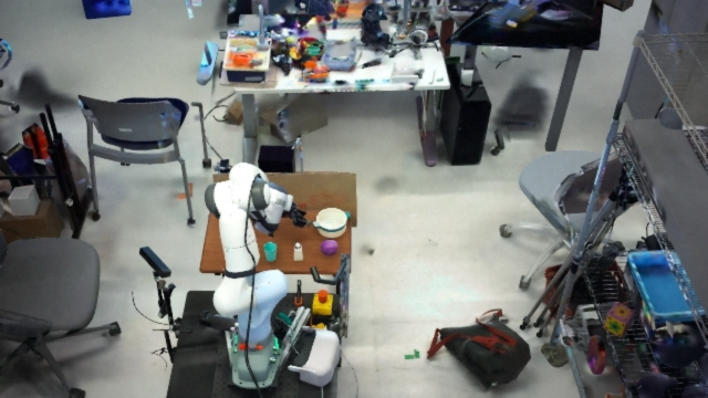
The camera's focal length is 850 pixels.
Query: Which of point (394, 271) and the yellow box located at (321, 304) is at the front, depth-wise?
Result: Going with the yellow box located at (321, 304).
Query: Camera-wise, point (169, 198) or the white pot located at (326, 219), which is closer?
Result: The white pot located at (326, 219), it seems.
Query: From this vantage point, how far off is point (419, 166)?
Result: I'd estimate 4.97 m.
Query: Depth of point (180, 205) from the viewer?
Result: Looks like 4.73 m.
